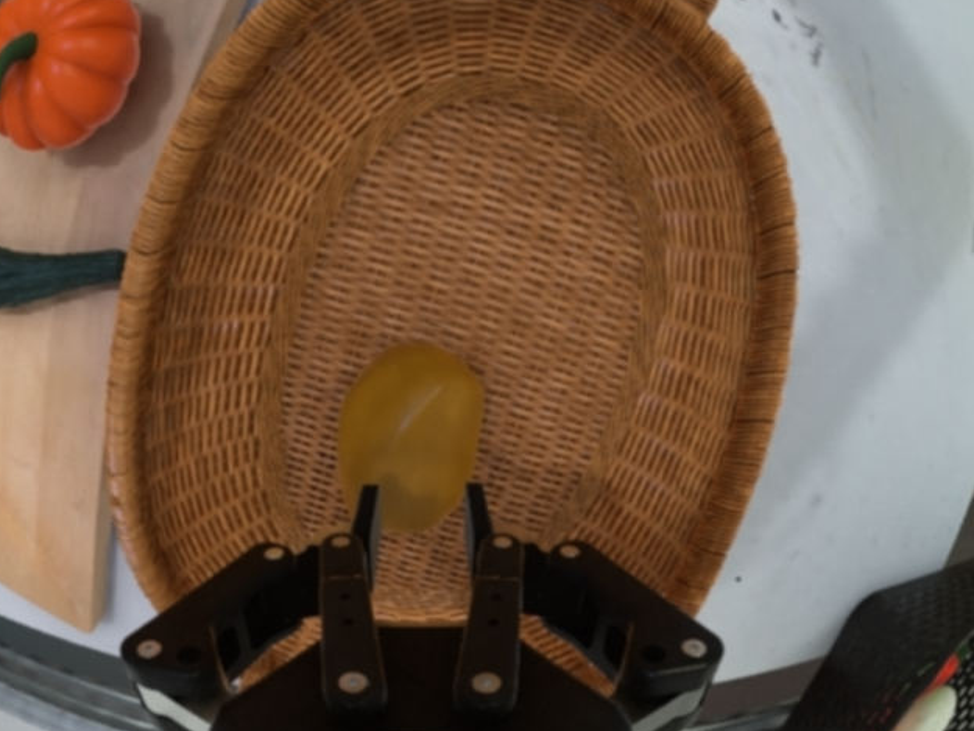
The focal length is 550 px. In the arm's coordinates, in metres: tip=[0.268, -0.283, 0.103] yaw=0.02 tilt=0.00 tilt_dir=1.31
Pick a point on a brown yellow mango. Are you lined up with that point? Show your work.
Brown yellow mango: pixel (388, 430)
Where the gripper would land: (422, 477)
Error right in the image ≈ -0.014 m
Error up in the image ≈ 0.021 m
Image right, in the arm's axes = (cos(yaw), sin(yaw)) = (cos(0.02), sin(0.02)) = (1.000, 0.020)
Image up, in the arm's axes = (-sin(yaw), cos(yaw)) = (-0.020, 1.000)
Move = error right * image right + error up * image up = -0.014 * (1.000, 0.020) + 0.021 * (-0.020, 1.000) = (-0.014, 0.021) m
Target = tip + move = (0.268, -0.283) + (-0.014, 0.021) = (0.254, -0.262) m
Distance to move = sqrt((-0.014)^2 + 0.021^2) = 0.025 m
Lined up (within 0.02 m)? 0.025 >= 0.02, so no
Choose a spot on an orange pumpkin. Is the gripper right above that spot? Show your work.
Orange pumpkin: pixel (69, 44)
Where the gripper would land: (422, 477)
Error right in the image ≈ -0.140 m
Error up in the image ≈ 0.179 m
Image right, in the arm's axes = (cos(yaw), sin(yaw)) = (cos(0.02), sin(0.02)) = (1.000, 0.020)
Image up, in the arm's axes = (-sin(yaw), cos(yaw)) = (-0.020, 1.000)
Move = error right * image right + error up * image up = -0.140 * (1.000, 0.020) + 0.179 * (-0.020, 1.000) = (-0.144, 0.176) m
Target = tip + move = (0.268, -0.283) + (-0.144, 0.176) = (0.124, -0.107) m
Distance to move = sqrt((-0.144)^2 + 0.176^2) = 0.227 m
Lined up (within 0.02 m)? 0.227 >= 0.02, so no
